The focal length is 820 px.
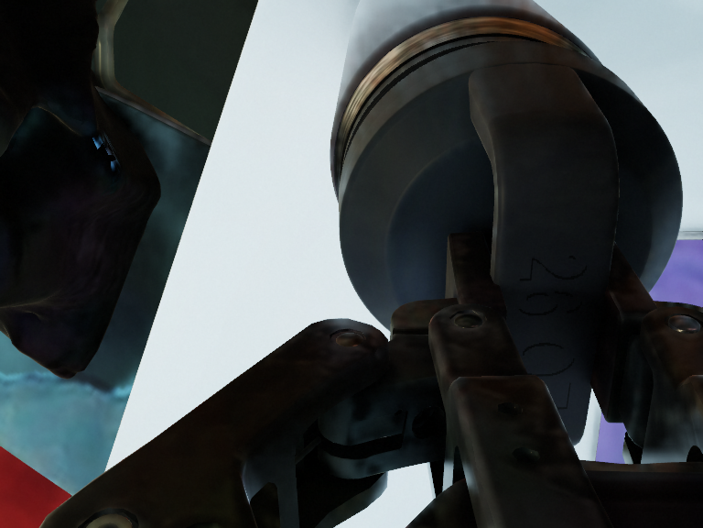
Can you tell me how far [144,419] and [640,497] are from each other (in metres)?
0.461

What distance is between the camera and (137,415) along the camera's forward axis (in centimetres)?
51.7

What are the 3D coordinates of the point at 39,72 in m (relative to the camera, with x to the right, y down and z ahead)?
(-0.196, -0.120, 0.518)

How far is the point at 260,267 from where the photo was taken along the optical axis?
470 millimetres

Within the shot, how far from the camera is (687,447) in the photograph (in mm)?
103

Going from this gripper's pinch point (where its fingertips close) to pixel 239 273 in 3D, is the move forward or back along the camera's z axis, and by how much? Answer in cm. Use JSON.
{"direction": "forward", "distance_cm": 30.2}

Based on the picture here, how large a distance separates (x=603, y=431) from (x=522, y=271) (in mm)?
393

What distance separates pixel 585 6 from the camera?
1.326ft

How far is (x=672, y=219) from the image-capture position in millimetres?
175

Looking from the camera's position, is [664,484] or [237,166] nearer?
[664,484]

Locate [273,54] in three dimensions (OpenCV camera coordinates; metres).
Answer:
(-0.040, -0.107, 0.419)

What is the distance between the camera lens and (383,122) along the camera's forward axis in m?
0.169

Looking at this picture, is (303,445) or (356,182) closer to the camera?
(303,445)

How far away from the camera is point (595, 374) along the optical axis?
0.150 meters

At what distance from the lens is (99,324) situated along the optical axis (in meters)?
0.683

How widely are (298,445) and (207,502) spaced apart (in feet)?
0.111

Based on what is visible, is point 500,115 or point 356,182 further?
point 356,182

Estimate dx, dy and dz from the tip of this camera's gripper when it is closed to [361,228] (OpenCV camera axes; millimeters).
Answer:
(-34, -9, 4)

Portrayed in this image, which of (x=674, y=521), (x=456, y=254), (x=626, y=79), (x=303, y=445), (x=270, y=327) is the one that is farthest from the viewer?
(x=270, y=327)

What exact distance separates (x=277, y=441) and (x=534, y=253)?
59 mm

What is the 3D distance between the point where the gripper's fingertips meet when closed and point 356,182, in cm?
3.9

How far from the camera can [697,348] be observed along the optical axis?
0.118m

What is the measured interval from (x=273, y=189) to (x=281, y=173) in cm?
1.0

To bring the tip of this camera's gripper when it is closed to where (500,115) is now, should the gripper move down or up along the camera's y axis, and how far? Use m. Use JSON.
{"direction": "up", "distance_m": 0.027}

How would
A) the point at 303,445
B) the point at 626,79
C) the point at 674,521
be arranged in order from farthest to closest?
the point at 626,79 → the point at 303,445 → the point at 674,521

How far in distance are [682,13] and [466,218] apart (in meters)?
0.296

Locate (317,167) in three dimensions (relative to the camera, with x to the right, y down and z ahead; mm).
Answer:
(-19, -52, 444)
